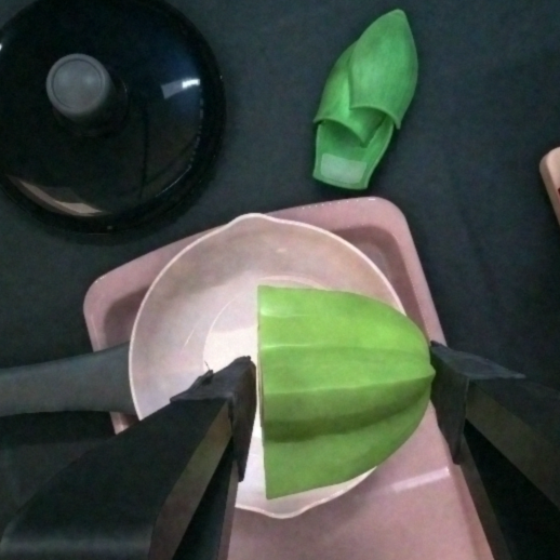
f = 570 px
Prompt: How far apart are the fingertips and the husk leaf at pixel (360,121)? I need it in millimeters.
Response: 147 millimeters

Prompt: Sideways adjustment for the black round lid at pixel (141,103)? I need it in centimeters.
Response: 7.6 centimeters to the left

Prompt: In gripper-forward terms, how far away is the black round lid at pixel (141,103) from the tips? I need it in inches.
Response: 5.8 inches

